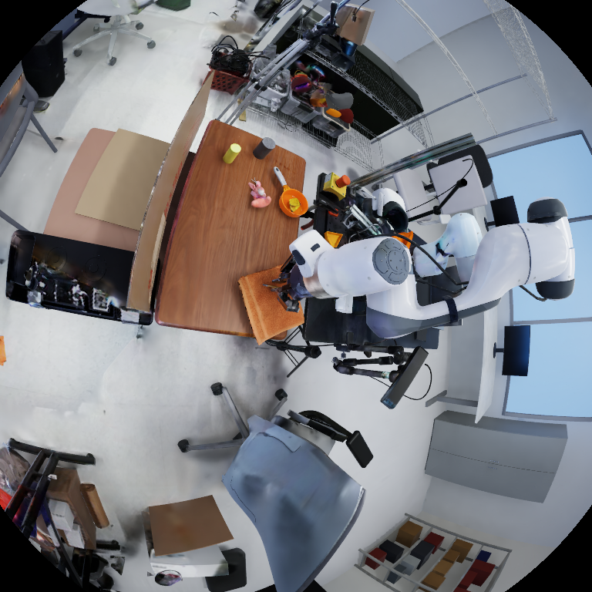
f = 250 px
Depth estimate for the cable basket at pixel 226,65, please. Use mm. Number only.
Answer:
1108
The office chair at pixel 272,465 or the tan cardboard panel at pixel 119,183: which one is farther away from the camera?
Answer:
office chair
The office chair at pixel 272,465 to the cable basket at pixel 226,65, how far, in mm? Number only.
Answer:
2170
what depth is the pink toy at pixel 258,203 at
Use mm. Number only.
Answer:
626
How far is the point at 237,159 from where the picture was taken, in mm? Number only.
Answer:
623
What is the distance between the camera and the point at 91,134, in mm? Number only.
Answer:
467
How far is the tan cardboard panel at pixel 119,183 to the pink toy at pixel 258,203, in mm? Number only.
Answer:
420
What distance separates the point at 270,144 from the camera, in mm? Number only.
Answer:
615
